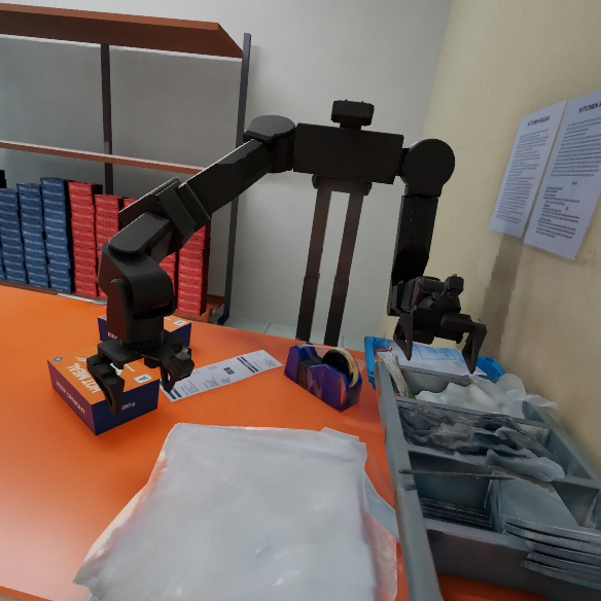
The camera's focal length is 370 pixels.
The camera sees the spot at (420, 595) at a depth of 34cm.
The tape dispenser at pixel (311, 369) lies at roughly 75cm from the camera.
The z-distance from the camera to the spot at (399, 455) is 50cm.
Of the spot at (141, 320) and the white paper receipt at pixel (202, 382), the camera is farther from the white paper receipt at pixel (202, 382).
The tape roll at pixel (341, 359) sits 72cm from the camera.
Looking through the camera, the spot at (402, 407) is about 62cm away.
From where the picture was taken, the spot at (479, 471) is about 51cm away.
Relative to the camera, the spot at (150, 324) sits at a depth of 49cm.
